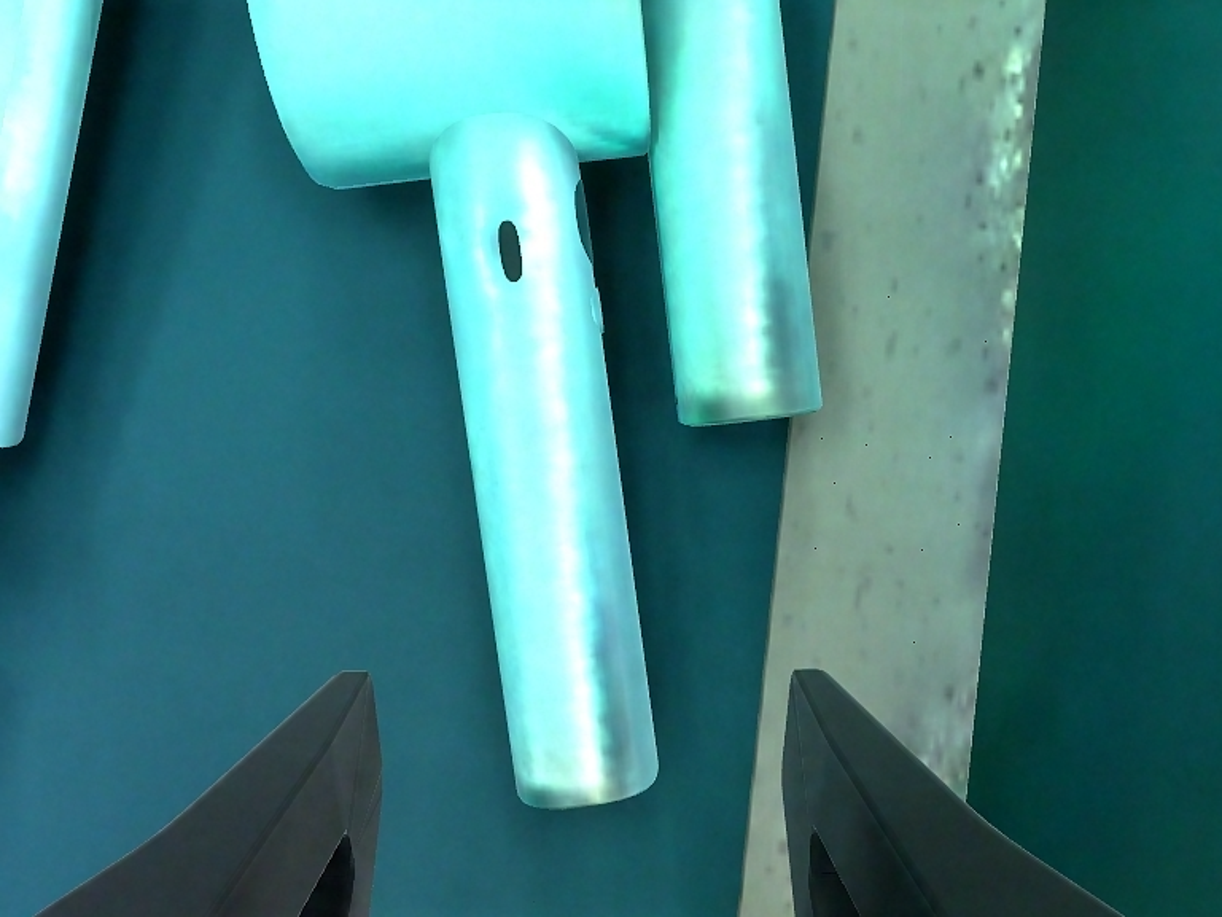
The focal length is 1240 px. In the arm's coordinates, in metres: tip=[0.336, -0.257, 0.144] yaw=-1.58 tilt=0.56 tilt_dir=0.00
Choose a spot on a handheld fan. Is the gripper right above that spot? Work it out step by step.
Handheld fan: at (357, 107)
Spot straight below the gripper: (588, 642)
Gap right in the picture ≈ -0.033 m
Gap up in the picture ≈ 0.076 m
Picture right, in the arm's axes = (cos(yaw), sin(yaw)) = (cos(-1.58), sin(-1.58)) = (-0.009, -1.000)
Picture up, in the arm's axes = (-sin(yaw), cos(yaw)) = (1.000, -0.009)
Move = gap right * picture right + gap up * picture up = -0.033 * (-0.009, -1.000) + 0.076 * (1.000, -0.009) = (0.076, 0.032) m
New position = tip + move = (0.336, -0.257) + (0.076, 0.032) = (0.412, -0.225) m
Distance to move = sqrt(0.076^2 + 0.032^2) = 0.082 m
Lined up (within 0.02 m)? 0.082 >= 0.02, so no
